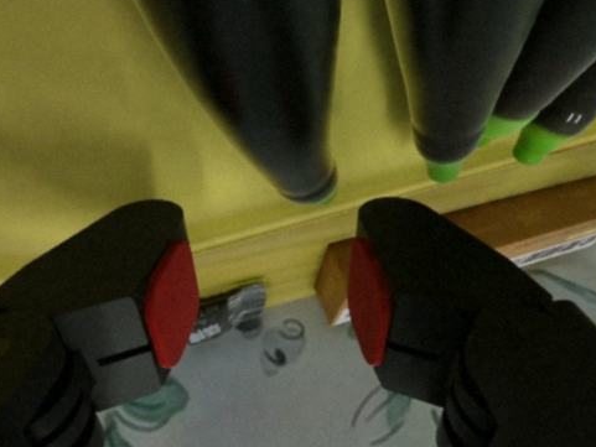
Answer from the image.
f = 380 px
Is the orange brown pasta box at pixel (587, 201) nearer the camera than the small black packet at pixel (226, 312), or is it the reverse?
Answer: small black packet
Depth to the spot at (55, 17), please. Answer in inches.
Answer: 3.6
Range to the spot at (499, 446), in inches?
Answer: 2.9
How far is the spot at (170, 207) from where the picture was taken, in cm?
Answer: 12.5
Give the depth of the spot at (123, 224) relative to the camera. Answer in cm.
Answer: 11.6
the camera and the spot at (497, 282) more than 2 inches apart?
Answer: yes
